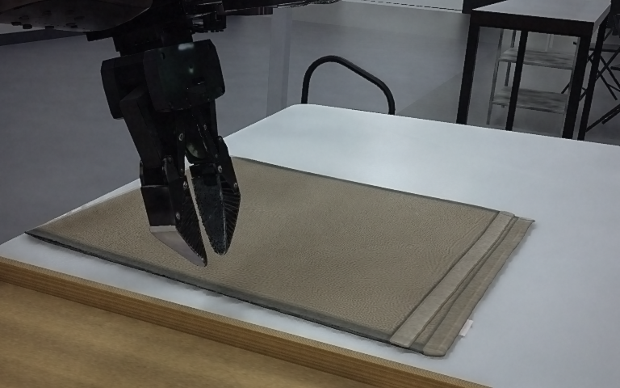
The estimated depth of the wooden tray wall at pixel 209,326 from the camera is 520 millimetres.
Point 576,288 and the wooden tray wall at pixel 209,326 sit about 337 millimetres from each other.
From where the picture was taken, point 461,111 is about 2141 millimetres away.
The actual distance between point 85,27 and point 520,269 is close to 435 millimetres.
The distance of point 295,132 from point 461,111 is about 1126 millimetres.
From the viewpoint of this photo, point 537,21 is 1990 millimetres away.
Point 520,269 sits 689 millimetres from the camera.
Between point 537,21 and point 120,300, the distance is 1716 millimetres.
